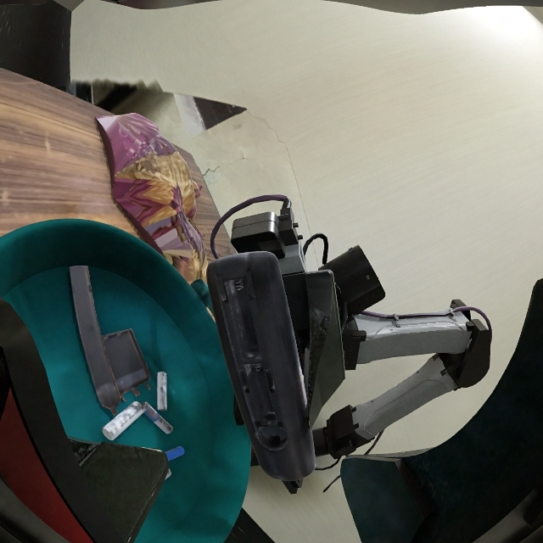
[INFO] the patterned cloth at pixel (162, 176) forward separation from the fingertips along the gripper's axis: 318 mm.
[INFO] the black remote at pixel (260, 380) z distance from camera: 170 mm.
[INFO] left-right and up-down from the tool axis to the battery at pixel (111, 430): 125 mm to the left; 58 mm down.
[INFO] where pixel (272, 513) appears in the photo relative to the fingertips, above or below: Below.
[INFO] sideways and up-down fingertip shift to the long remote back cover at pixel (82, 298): 169 mm to the left; 48 mm up.
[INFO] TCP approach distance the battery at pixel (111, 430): 68 mm.
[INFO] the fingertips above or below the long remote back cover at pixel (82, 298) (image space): Below.
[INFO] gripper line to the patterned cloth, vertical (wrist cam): 215 mm up.
